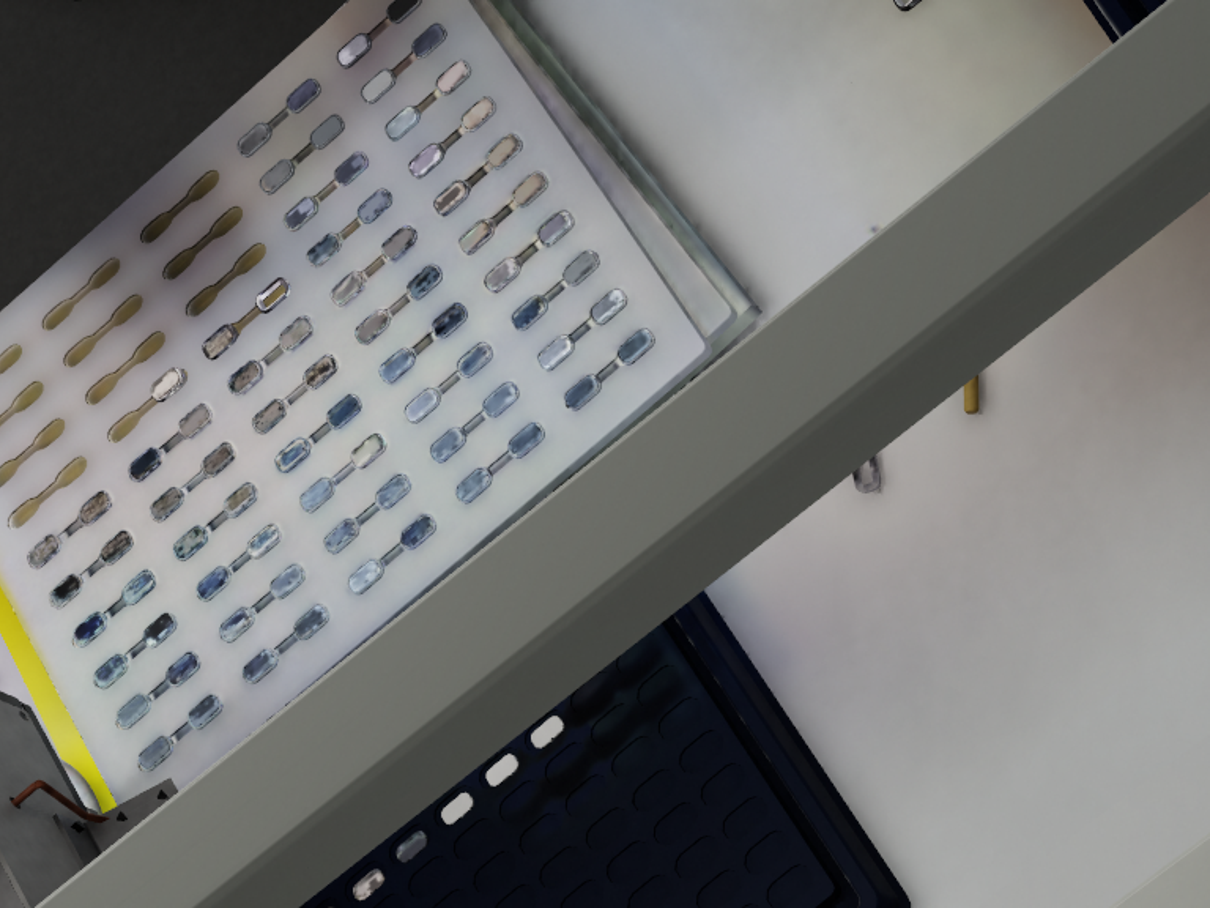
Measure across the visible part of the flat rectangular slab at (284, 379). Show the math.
Real span ≈ 28.4 cm
Opposite edges: (8, 601), (575, 147)
Span in the image = √((575 − 8)² + (601 − 147)²) = 726 px
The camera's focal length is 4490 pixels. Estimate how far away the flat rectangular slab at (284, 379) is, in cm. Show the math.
Distance from the camera = focal length × real span ÷ span in the image = 4490 × 28.4 ÷ 726 = 175.6 cm
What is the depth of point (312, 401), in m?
1.691
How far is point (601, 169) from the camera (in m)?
1.662
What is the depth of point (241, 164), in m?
1.740
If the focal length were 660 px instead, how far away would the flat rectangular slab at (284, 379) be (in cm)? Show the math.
Distance from the camera = focal length × real span ÷ span in the image = 660 × 28.4 ÷ 726 = 25.8 cm
